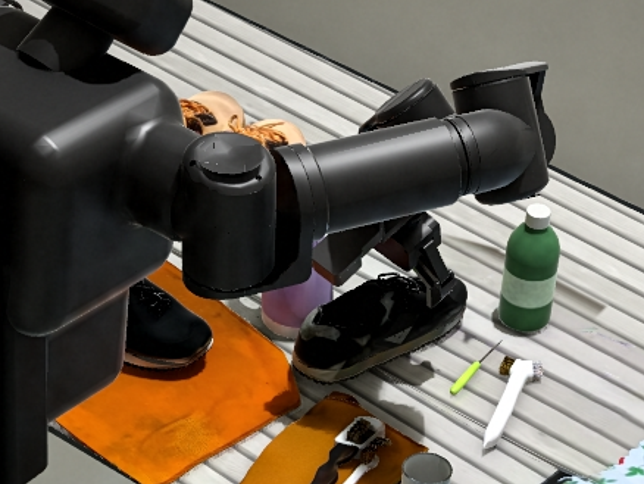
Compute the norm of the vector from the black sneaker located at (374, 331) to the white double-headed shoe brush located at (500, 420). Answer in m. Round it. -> 0.2
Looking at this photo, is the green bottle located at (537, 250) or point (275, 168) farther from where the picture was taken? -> green bottle located at (537, 250)
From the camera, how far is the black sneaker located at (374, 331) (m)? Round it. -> 3.0
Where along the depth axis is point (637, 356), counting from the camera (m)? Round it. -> 3.1
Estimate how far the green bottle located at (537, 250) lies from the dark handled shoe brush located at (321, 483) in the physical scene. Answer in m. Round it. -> 0.4
